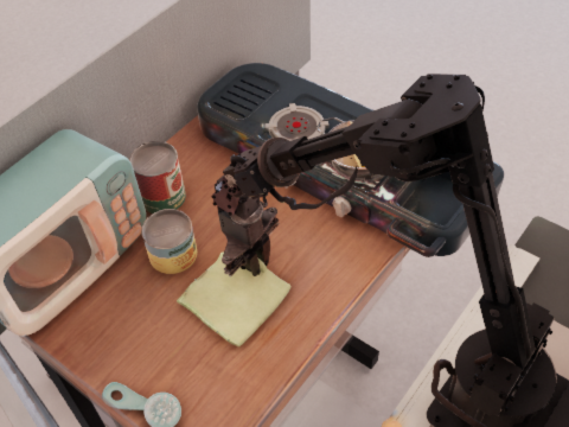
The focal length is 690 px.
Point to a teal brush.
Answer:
(161, 406)

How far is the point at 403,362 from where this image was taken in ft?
5.109

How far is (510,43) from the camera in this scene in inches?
89.69

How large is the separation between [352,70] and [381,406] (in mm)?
1134

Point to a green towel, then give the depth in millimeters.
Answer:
[223, 307], 855 millimeters

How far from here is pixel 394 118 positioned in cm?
53.5

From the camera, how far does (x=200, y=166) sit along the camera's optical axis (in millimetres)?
1024

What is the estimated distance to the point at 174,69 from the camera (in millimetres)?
1013

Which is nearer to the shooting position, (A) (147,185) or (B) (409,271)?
(A) (147,185)

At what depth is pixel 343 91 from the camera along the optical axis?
2.154 meters

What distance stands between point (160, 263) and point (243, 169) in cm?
26.0

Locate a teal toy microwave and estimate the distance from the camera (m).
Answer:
(75,201), 0.794 m

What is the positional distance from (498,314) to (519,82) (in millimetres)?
1709

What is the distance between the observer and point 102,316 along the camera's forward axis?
862mm

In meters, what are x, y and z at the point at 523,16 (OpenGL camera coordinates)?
(0.807, 0.668, -2.370)

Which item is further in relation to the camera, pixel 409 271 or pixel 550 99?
pixel 550 99

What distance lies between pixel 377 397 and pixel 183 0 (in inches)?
37.35

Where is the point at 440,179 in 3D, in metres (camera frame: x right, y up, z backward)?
(0.217, 0.047, -0.972)

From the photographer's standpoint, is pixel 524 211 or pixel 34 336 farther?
pixel 524 211

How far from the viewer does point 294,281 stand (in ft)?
2.909
